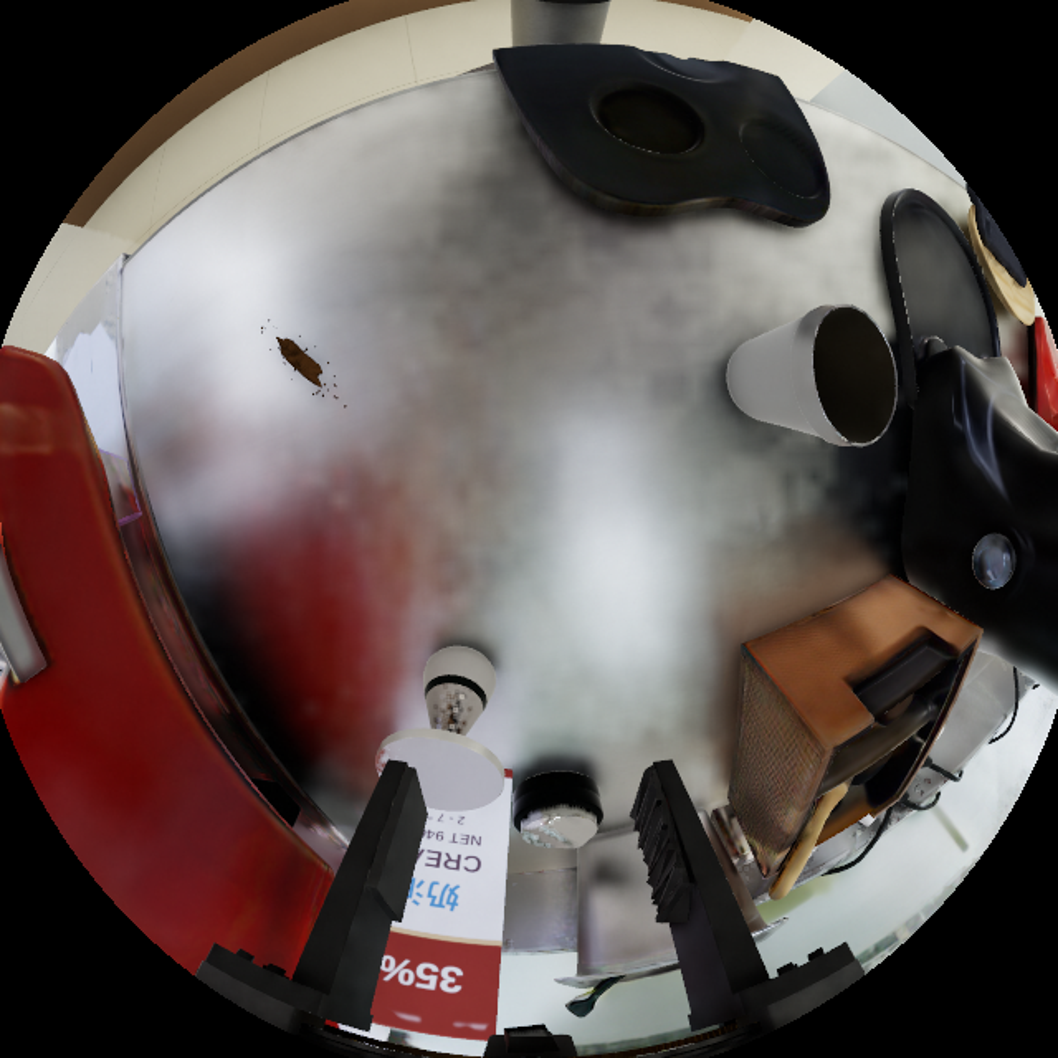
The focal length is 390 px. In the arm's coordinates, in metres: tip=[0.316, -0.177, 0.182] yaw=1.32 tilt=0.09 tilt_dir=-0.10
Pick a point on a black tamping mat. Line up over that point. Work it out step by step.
Black tamping mat: pixel (619, 131)
Spot straight below the gripper: (527, 626)
Gap right in the image: about 0.051 m
Gap up in the image: about 0.286 m
Image right, in the arm's axes = (cos(yaw), sin(yaw)) = (cos(1.32), sin(1.32)) = (0.248, 0.969)
Image up, in the arm's axes = (-sin(yaw), cos(yaw)) = (-0.969, 0.248)
Move = gap right * image right + gap up * image up = 0.051 * (0.248, 0.969) + 0.286 * (-0.969, 0.248) = (-0.264, 0.120) m
New position = tip + move = (0.316, -0.177) + (-0.264, 0.120) = (0.052, -0.057) m
Distance to move = sqrt((-0.264)^2 + 0.120^2) = 0.290 m
Lined up to begin with (within 0.02 m)? 0.290 >= 0.02, so no
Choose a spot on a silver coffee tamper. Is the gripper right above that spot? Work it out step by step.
Silver coffee tamper: pixel (455, 756)
Spot straight below the gripper: (527, 626)
Gap right in the image: about -0.030 m
Gap up in the image: about -0.014 m
Image right, in the arm's axes = (cos(yaw), sin(yaw)) = (cos(1.32), sin(1.32)) = (0.248, 0.969)
Image up, in the arm's axes = (-sin(yaw), cos(yaw)) = (-0.969, 0.248)
Move = gap right * image right + gap up * image up = -0.030 * (0.248, 0.969) + (-0.014) * (-0.969, 0.248) = (0.006, -0.033) m
New position = tip + move = (0.316, -0.177) + (0.006, -0.033) = (0.322, -0.210) m
Distance to move = sqrt(0.006^2 + (-0.033)^2) = 0.034 m
Lined up (within 0.02 m)? 0.034 >= 0.02, so no
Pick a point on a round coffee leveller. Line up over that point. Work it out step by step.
Round coffee leveller: pixel (566, 807)
Spot straight below the gripper: (527, 626)
Gap right in the image: about 0.027 m
Gap up in the image: about -0.140 m
Image right, in the arm's axes = (cos(yaw), sin(yaw)) = (cos(1.32), sin(1.32)) = (0.248, 0.969)
Image up, in the arm's axes = (-sin(yaw), cos(yaw)) = (-0.969, 0.248)
Move = gap right * image right + gap up * image up = 0.027 * (0.248, 0.969) + (-0.140) * (-0.969, 0.248) = (0.142, -0.009) m
New position = tip + move = (0.316, -0.177) + (0.142, -0.009) = (0.458, -0.186) m
Distance to move = sqrt(0.142^2 + (-0.009)^2) = 0.142 m
Lined up to begin with (within 0.02 m)? 0.142 >= 0.02, so no
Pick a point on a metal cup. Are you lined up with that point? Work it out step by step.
Metal cup: pixel (857, 390)
Spot straight below the gripper: (527, 626)
Gap right in the image: about 0.149 m
Gap up in the image: about 0.137 m
Image right, in the arm's axes = (cos(yaw), sin(yaw)) = (cos(1.32), sin(1.32)) = (0.248, 0.969)
Image up, in the arm's axes = (-sin(yaw), cos(yaw)) = (-0.969, 0.248)
Move = gap right * image right + gap up * image up = 0.149 * (0.248, 0.969) + 0.137 * (-0.969, 0.248) = (-0.096, 0.178) m
New position = tip + move = (0.316, -0.177) + (-0.096, 0.178) = (0.220, 0.001) m
Distance to move = sqrt((-0.096)^2 + 0.178^2) = 0.202 m
Lined up (within 0.02 m)? 0.202 >= 0.02, so no
